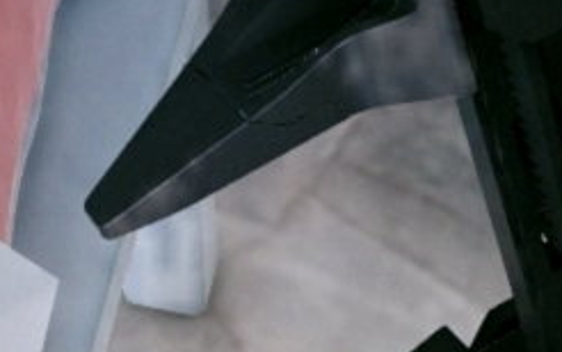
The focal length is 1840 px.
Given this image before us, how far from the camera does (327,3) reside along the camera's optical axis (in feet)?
1.176

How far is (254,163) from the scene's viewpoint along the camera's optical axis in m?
0.343

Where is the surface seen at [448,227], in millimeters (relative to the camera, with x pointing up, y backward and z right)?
(-28, -1014, 92)

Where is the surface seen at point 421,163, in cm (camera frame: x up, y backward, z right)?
(0.7, -103.9, 7.8)

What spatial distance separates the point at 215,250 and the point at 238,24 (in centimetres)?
61.5

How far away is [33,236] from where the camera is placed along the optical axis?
2.065ft

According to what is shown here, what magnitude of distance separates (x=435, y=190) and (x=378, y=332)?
102 millimetres

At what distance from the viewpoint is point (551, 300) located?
40.2cm

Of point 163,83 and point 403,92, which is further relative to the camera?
point 163,83

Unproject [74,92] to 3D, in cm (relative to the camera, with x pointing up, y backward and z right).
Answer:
(3.0, -67.0, -7.5)

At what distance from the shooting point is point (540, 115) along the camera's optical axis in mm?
359

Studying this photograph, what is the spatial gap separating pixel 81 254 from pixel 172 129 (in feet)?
0.934

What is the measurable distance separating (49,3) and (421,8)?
34.5 cm

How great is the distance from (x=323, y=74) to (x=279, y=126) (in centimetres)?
1.3

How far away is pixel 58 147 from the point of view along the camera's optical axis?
654 mm

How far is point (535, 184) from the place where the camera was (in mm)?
384

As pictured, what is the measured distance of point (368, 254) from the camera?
99.7 centimetres

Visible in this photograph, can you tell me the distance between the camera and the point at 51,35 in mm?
686

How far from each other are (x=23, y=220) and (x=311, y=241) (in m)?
0.381
